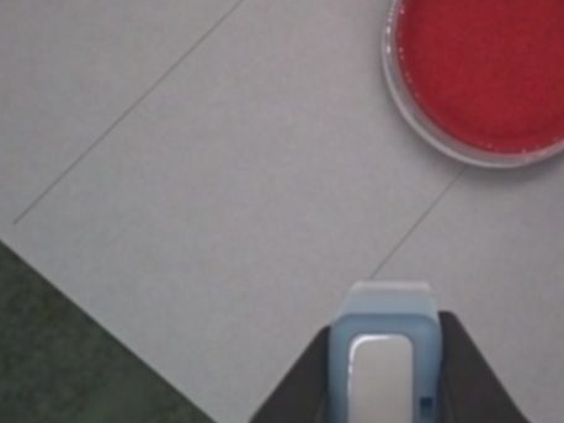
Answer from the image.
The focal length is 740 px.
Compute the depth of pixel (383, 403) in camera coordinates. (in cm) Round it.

9

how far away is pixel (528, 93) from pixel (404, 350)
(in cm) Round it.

17

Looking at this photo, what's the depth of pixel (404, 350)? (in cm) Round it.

9

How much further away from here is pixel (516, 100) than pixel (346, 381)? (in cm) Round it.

15

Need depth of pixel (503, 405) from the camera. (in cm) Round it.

8

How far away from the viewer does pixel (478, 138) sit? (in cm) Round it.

23

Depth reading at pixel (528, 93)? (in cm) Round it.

24

